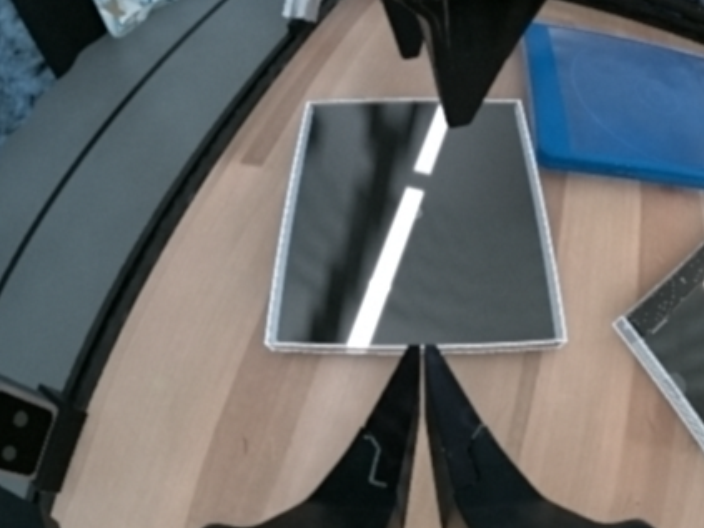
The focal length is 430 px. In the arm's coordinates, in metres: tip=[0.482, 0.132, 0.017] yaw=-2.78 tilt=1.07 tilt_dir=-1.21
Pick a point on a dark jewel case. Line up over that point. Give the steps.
Dark jewel case: pixel (463, 272)
Spot straight below the gripper: (419, 389)
Gap right in the image: about 0.018 m
Gap up in the image: about 0.049 m
Image right, in the arm's axes = (cos(yaw), sin(yaw)) = (cos(-2.78), sin(-2.78)) = (-0.935, -0.354)
Image up, in the arm's axes = (-sin(yaw), cos(yaw)) = (0.354, -0.935)
Move = gap right * image right + gap up * image up = 0.018 * (-0.935, -0.354) + 0.049 * (0.354, -0.935) = (0.001, -0.052) m
Goal = tip + move = (0.482, 0.132) + (0.001, -0.052) = (0.483, 0.080) m
Length of the move = sqrt(0.001^2 + (-0.052)^2) = 0.052 m
Lined up to begin with (within 0.02 m)? 0.052 >= 0.02, so no
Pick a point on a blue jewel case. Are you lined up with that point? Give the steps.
Blue jewel case: pixel (674, 127)
Spot straight below the gripper: (419, 389)
Gap right in the image: about 0.159 m
Gap up in the image: about 0.140 m
Image right, in the arm's axes = (cos(yaw), sin(yaw)) = (cos(-2.78), sin(-2.78)) = (-0.935, -0.354)
Image up, in the arm's axes = (-sin(yaw), cos(yaw)) = (0.354, -0.935)
Move = gap right * image right + gap up * image up = 0.159 * (-0.935, -0.354) + 0.140 * (0.354, -0.935) = (-0.099, -0.187) m
Goal = tip + move = (0.482, 0.132) + (-0.099, -0.187) = (0.383, -0.055) m
Length of the move = sqrt((-0.099)^2 + (-0.187)^2) = 0.212 m
Lined up (within 0.02 m)? 0.212 >= 0.02, so no
